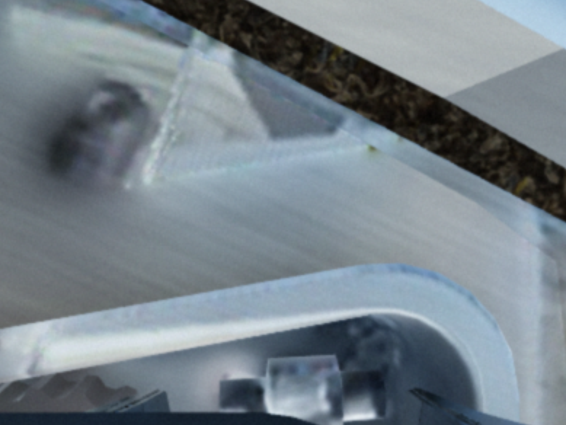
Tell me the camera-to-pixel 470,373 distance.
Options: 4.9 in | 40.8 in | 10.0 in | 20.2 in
4.9 in
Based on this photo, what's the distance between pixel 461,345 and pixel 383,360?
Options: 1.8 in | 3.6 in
1.8 in
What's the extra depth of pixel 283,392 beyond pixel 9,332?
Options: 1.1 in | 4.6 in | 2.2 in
1.1 in
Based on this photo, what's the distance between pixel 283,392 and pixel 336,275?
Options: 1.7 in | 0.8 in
1.7 in
